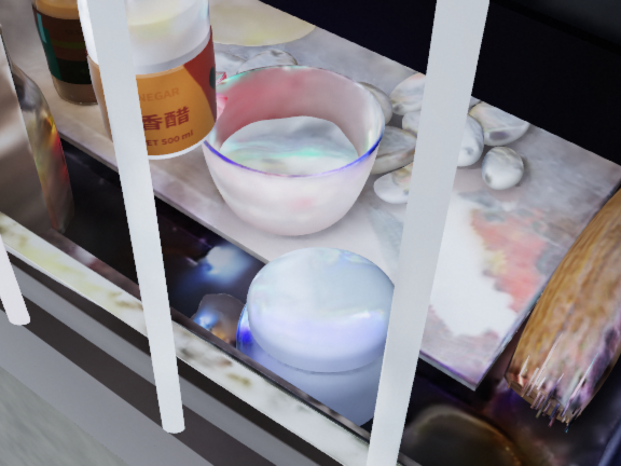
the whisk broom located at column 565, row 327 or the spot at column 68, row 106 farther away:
the spot at column 68, row 106
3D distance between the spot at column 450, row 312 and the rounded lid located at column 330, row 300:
7 inches
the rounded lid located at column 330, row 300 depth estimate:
24 inches
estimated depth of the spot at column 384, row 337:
23 inches
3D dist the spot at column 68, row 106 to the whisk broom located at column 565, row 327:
22 inches
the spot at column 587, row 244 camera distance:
30 inches
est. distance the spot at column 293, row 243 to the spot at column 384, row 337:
8 inches
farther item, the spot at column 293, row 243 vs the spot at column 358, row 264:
the spot at column 293, row 243
